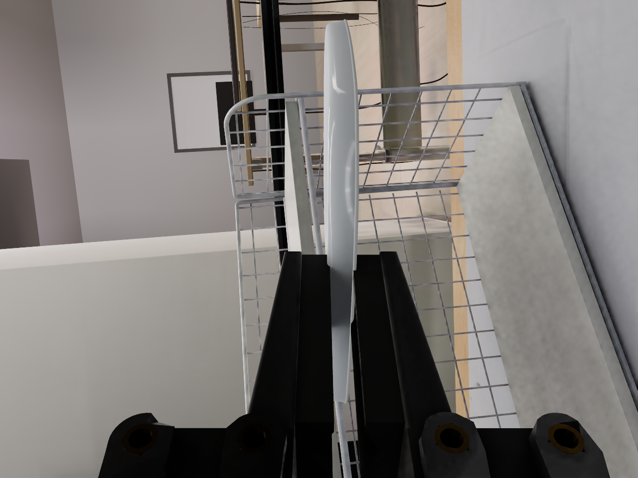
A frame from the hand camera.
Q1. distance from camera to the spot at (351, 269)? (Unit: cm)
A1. 14.3

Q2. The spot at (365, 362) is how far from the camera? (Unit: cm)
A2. 11.7

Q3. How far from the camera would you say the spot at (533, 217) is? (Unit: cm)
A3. 42.4

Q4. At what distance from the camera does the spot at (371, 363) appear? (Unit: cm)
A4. 11.6

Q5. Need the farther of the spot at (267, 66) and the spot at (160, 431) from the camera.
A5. spot at (267, 66)

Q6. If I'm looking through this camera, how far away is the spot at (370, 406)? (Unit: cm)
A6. 10.7

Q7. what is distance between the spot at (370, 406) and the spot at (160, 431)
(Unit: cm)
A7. 4.0

